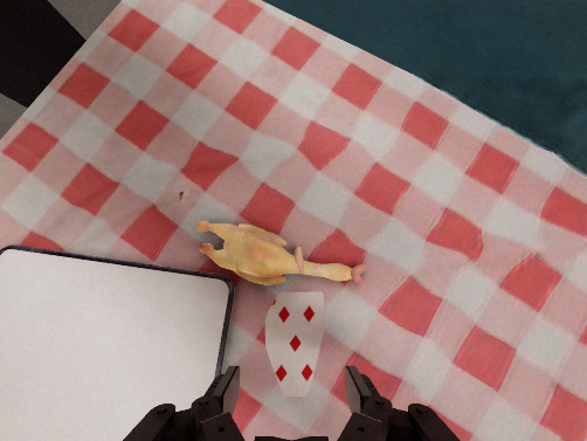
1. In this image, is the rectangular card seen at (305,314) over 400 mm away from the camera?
No.
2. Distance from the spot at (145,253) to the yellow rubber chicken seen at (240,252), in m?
0.105 m.
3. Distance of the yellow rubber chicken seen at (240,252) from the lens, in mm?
183 mm.
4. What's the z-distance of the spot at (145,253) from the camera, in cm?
21.7 cm.
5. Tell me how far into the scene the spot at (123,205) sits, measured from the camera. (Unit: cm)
22.4 cm.
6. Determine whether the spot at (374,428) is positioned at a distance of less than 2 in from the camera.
No.
